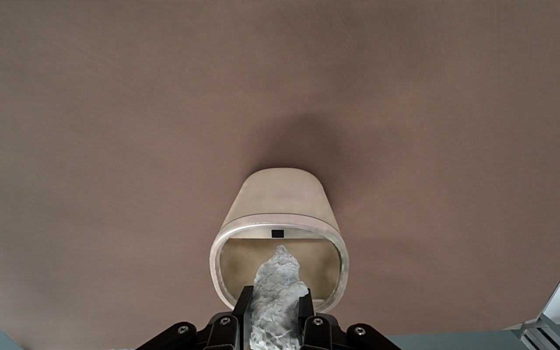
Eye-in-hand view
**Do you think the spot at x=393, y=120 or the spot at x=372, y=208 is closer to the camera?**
The spot at x=393, y=120

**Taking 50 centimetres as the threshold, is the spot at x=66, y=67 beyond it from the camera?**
No

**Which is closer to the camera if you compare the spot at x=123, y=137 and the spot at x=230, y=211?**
The spot at x=230, y=211

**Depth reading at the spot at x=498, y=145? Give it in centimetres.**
27.0 centimetres

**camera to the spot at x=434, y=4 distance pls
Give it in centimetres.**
21.3 centimetres

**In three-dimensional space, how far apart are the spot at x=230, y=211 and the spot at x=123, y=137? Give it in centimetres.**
19.5 centimetres

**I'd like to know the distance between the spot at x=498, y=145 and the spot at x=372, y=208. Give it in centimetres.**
17.5 centimetres

